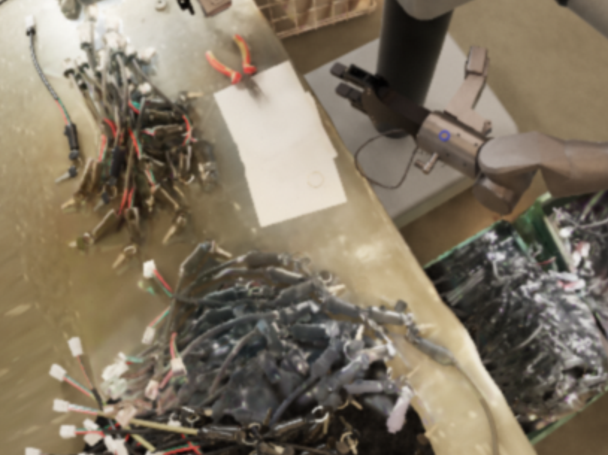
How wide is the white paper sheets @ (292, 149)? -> about 149 mm
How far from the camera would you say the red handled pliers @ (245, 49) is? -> about 950 mm
